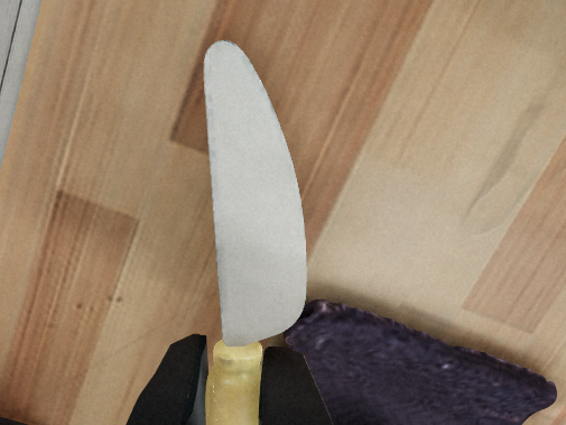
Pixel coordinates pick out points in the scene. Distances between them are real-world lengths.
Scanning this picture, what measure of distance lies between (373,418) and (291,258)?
97mm

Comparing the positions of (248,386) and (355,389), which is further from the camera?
(355,389)

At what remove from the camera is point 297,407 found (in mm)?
133

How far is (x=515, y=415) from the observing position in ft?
0.680

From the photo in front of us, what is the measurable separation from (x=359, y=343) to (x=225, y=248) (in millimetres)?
72

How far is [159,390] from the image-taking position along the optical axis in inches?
5.36

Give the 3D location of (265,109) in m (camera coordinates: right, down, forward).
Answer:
(-0.004, -0.025, 0.132)

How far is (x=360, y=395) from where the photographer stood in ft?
0.668

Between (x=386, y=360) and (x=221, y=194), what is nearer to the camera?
(x=221, y=194)

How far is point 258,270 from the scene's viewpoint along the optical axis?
14.5cm

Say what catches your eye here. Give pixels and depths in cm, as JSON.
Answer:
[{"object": "knife", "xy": [232, 105], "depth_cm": 13.2}]

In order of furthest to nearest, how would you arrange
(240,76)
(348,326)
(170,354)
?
(348,326), (170,354), (240,76)

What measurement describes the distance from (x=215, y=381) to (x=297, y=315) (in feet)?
0.097

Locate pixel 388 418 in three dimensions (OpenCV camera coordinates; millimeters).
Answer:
(40, 78, 208)

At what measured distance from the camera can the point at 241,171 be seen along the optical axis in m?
0.137

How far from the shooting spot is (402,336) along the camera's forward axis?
19.2 centimetres

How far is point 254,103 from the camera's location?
0.432ft

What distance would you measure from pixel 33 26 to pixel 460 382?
0.186m
